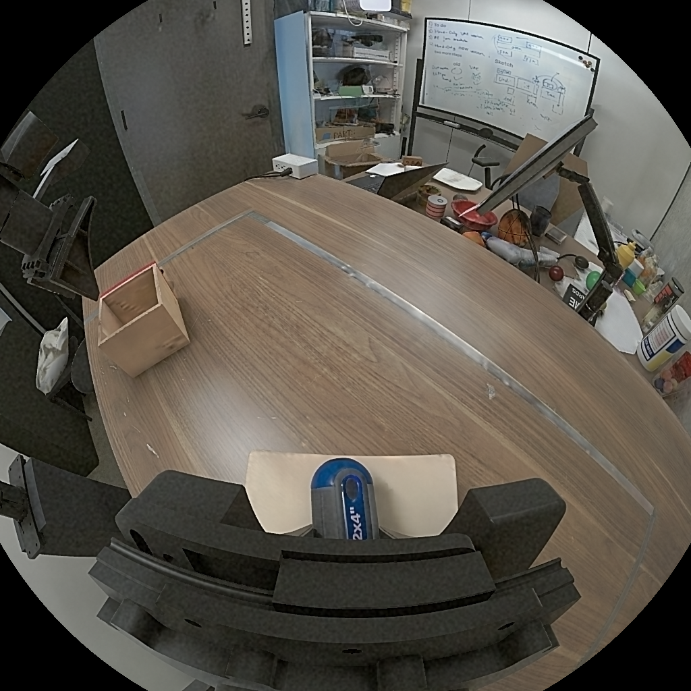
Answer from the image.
<question>Which one is more distant from the lens: the white box at [295, 161] or the drawer at [149, 323]? Tell me briefly.</question>
<answer>The white box is further away.</answer>
<question>camera to the white slab at [451, 180] distance pls
Give it in inches. Tell me briefly.</question>
<answer>Depth: 39.6in.</answer>
<question>Estimate how far the drawer at [149, 323] lies from the white box at [295, 161] in the physical scene. Give it in inches. Tell me briefly.</question>
<answer>About 24.9in.</answer>
<question>Tell me the distance from the camera to the white wipes canister at [653, 353]. Give it in inches. Tell me briefly.</question>
<answer>Depth: 17.0in.</answer>
<question>Between the spot at [534, 271] and the spot at [109, 327], which is further from where the shot was taken? Tell me briefly.</question>
<answer>The spot at [534, 271] is the farther one.</answer>
